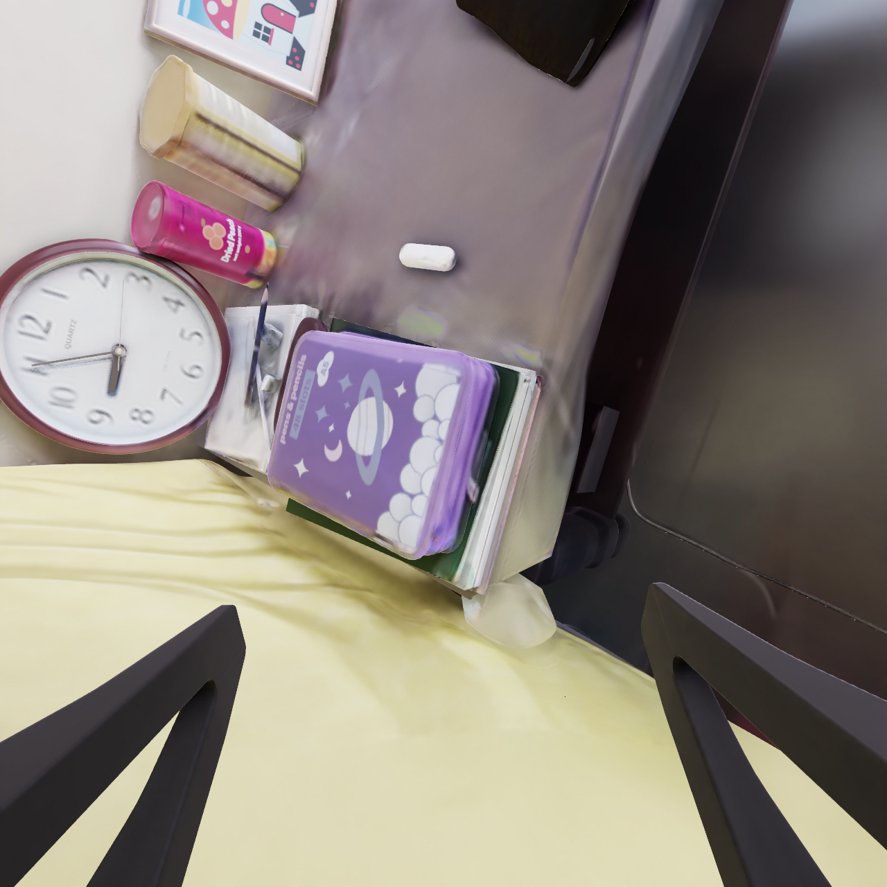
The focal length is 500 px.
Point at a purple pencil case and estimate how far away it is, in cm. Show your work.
Location: (390, 494)
Opposite edges: (361, 534), (402, 343)
Size in the image = √((402 − 361)² + (534 − 343)²) = 195 px
Physical size ≈ 18.2 cm
Depth = focal length × physical size ÷ size in the image = 500 × 18.2 ÷ 195 = 46.7 cm
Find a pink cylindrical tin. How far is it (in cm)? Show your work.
Location: (234, 256)
Opposite edges: (170, 223), (276, 260)
Size in the image = √((276 − 170)² + (260 − 223)²) = 112 px
Physical size ≈ 14.0 cm
Depth = focal length × physical size ÷ size in the image = 500 × 14.0 ÷ 112 = 62.5 cm
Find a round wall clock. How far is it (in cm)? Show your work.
Location: (101, 375)
Opposite edges: (115, 241), (115, 454)
Size in the image = 454 − 241 = 213 px
Physical size ≈ 26.1 cm
Depth = focal length × physical size ÷ size in the image = 500 × 26.1 ÷ 213 = 61.3 cm
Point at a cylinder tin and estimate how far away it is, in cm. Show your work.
Location: (237, 146)
Opposite edges: (187, 119), (299, 176)
Size in the image = √((299 − 187)² + (176 − 119)²) = 126 px
Physical size ≈ 14.7 cm
Depth = focal length × physical size ÷ size in the image = 500 × 14.7 ÷ 126 = 58.3 cm
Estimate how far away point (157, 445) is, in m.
0.676
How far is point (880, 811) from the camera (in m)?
0.054
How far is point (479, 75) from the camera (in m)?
0.521
